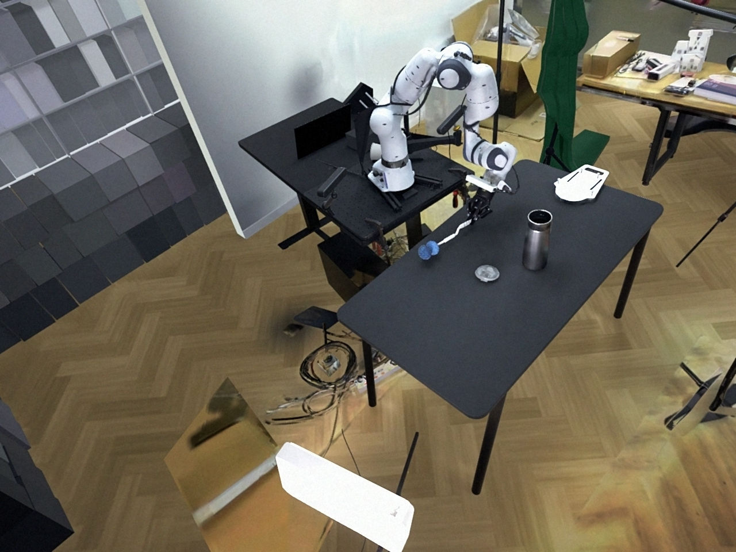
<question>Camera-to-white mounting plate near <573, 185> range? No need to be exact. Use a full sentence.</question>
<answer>The camera is separated from the white mounting plate near <573, 185> by 2.2 metres.</answer>
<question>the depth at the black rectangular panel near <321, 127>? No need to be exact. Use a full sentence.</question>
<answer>The camera is separated from the black rectangular panel near <321, 127> by 2.5 metres.</answer>
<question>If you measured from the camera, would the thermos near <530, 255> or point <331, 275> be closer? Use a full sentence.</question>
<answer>Of the thermos near <530, 255> and point <331, 275>, the one in front from the camera's view is the thermos near <530, 255>.</answer>
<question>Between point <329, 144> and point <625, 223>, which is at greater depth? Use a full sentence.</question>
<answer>Of point <329, 144> and point <625, 223>, the more distant from the viewpoint is point <329, 144>.</answer>
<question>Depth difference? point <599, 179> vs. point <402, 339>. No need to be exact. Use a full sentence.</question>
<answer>From the camera, point <599, 179> is more distant than point <402, 339> by 0.4 metres.</answer>
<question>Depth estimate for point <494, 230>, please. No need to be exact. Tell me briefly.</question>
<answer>Point <494, 230> lies at roughly 2.1 metres from the camera.</answer>
